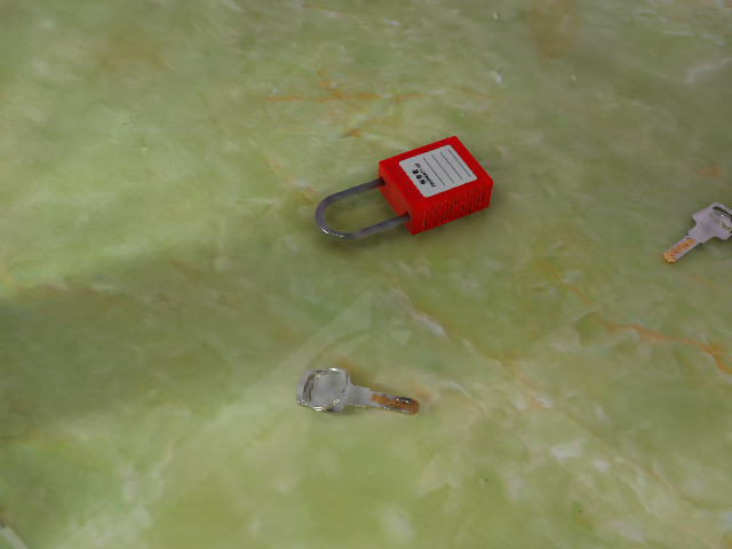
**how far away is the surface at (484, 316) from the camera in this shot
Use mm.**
392 millimeters

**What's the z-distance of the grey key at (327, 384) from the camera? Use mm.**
364 millimeters

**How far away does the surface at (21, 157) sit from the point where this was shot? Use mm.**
452 millimeters

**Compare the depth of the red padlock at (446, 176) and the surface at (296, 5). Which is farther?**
The surface at (296, 5)

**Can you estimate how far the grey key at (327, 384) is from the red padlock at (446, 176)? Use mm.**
125 millimeters

